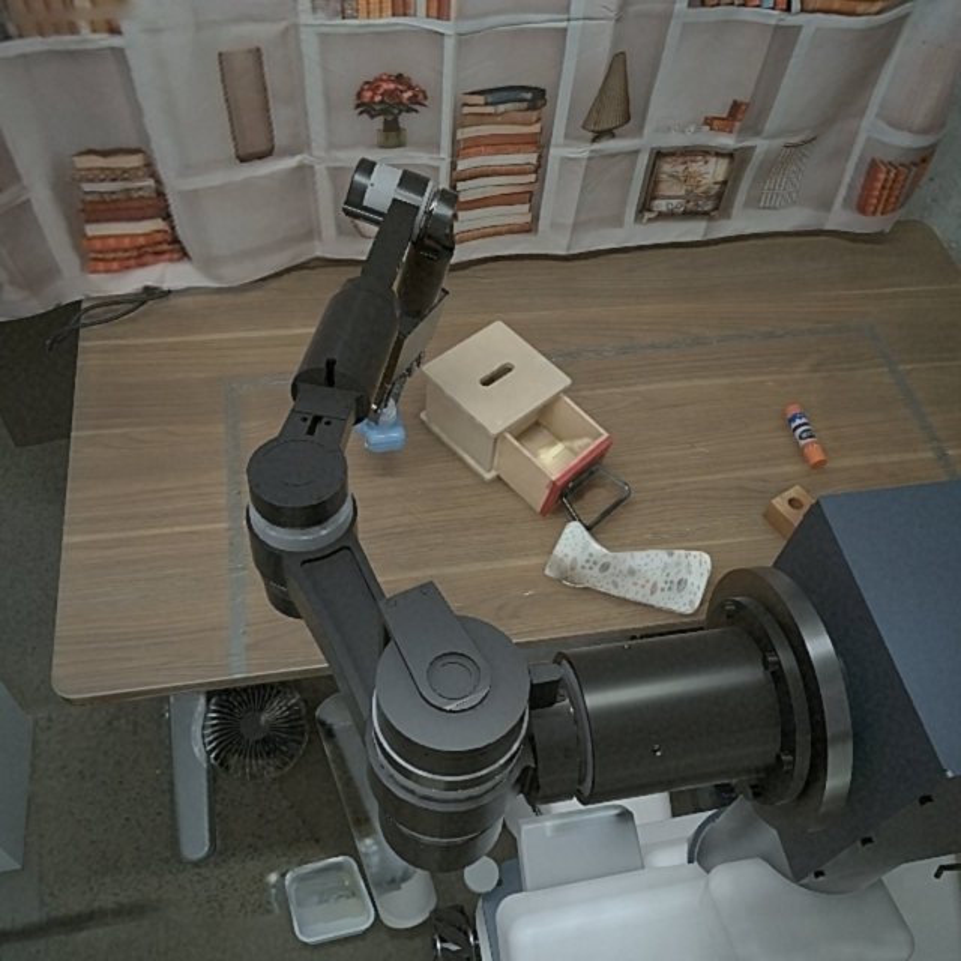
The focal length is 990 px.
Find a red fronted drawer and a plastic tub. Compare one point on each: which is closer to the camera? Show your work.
Red fronted drawer: at (568, 449), depth ≈ 141.6 cm
Plastic tub: at (326, 891), depth ≈ 186.2 cm
Comparison: 141.6 < 186.2
Answer: red fronted drawer
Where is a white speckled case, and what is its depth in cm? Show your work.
Pixel: (680, 587)
Edges: (554, 549), (705, 586)
Span in pixels = √((705 - 554)² + (586 - 549)²) = 155 px
Real span ≈ 20.1 cm
Distance = focal length × real span / span in pixels = 990 × 20.1 / 155 = 128.4 cm
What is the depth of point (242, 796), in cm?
195.4
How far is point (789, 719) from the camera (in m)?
0.572
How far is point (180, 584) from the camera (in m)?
1.246
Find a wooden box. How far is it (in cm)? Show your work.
Pixel: (508, 388)
Edges: (444, 441), (526, 342)
Span in pixels = √((526 - 444)² + (441 - 342)²) = 129 px
Real span ≈ 18.2 cm
Distance = focal length × real span / span in pixels = 990 × 18.2 / 129 = 139.7 cm
